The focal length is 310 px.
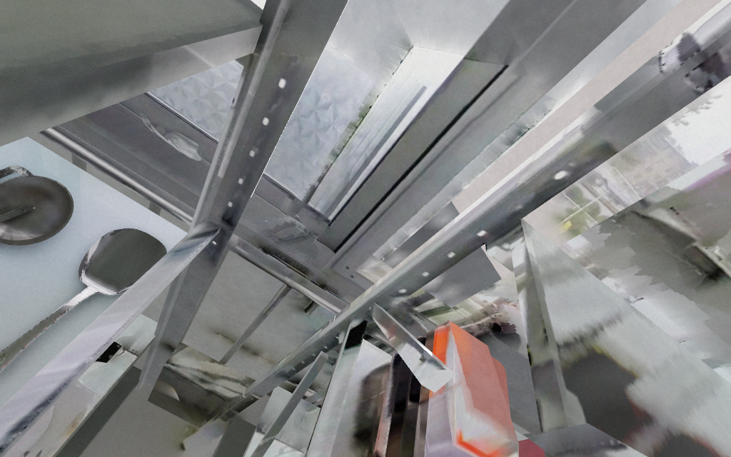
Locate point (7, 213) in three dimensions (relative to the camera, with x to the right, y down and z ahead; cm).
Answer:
(-52.0, -2.2, 45.7)

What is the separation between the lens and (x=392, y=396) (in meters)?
0.58

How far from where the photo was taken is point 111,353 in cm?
79.6

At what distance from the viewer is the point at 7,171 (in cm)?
47.9

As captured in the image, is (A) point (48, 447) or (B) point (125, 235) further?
(A) point (48, 447)

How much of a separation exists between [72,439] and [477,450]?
1.29 metres

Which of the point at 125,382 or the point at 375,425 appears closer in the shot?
the point at 375,425

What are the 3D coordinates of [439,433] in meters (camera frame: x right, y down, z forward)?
(0.104, 0.289, 0.444)

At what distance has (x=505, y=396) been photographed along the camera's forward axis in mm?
560

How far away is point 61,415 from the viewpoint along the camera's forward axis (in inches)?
27.42

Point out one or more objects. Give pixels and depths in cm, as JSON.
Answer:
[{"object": "steel wok spatula", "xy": [128, 256], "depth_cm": 50.7}, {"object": "steel ladle", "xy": [48, 201], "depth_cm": 48.2}]

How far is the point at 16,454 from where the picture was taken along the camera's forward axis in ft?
2.03

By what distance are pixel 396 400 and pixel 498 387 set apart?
172mm

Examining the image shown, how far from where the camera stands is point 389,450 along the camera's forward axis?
1.596 feet

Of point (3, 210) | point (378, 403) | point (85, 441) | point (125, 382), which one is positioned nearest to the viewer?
point (3, 210)

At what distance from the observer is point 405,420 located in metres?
0.49

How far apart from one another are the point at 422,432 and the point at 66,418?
0.79 meters

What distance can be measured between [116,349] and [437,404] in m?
0.82
